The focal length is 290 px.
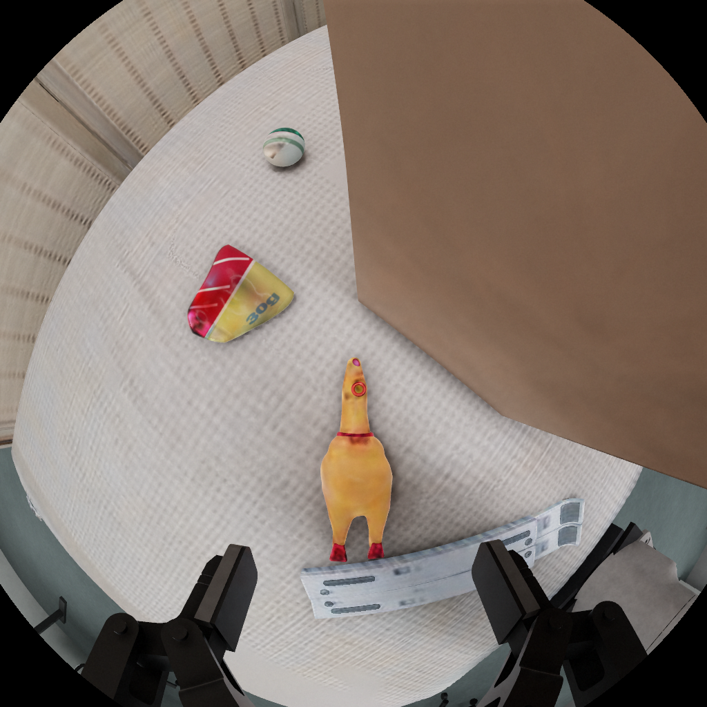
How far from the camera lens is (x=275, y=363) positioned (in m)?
0.22

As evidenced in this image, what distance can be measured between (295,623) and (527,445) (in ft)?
0.95

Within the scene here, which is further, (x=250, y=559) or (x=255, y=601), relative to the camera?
(x=255, y=601)

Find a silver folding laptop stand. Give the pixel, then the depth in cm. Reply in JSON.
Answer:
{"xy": [376, 593], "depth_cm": 19.4}

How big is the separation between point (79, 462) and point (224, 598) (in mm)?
325

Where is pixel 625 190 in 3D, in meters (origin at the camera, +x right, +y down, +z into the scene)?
(0.035, -0.021, 0.021)

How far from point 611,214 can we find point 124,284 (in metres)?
0.33

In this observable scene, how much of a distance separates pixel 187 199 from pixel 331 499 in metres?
0.30

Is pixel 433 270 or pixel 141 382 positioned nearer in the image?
pixel 433 270

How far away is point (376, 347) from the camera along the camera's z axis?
21.8cm

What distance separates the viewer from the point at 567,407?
9.3 cm

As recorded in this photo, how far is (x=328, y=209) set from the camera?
0.22 metres

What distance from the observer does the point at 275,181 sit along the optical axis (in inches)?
8.91

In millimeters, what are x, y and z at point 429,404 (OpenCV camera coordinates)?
(58, 39, 215)

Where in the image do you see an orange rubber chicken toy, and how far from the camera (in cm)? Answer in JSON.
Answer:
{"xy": [368, 480], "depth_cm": 17.2}

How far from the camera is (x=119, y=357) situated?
0.717 feet

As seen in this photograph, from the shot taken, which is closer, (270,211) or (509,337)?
(509,337)

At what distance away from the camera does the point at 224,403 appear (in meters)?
0.22

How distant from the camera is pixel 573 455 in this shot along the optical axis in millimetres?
212
